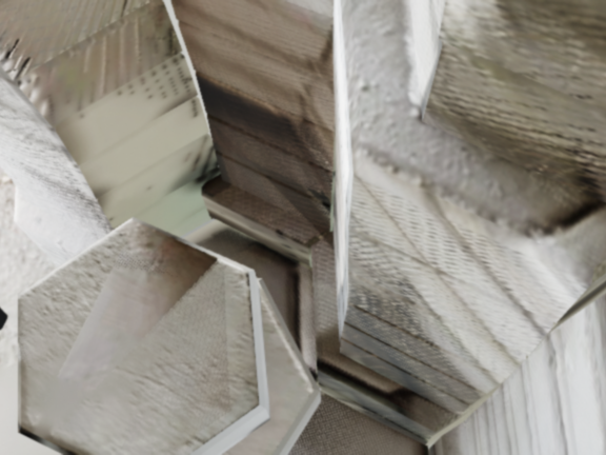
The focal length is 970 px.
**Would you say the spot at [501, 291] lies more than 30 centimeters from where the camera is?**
yes

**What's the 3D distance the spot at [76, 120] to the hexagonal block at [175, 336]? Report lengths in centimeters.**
20.2 centimeters

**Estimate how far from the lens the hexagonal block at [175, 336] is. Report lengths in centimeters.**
77.7 centimeters

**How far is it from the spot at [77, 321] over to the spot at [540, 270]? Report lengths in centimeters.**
46.2 centimeters

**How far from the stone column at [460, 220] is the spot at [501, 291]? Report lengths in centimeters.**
6.5 centimeters

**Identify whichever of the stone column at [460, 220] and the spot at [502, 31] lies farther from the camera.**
the stone column at [460, 220]

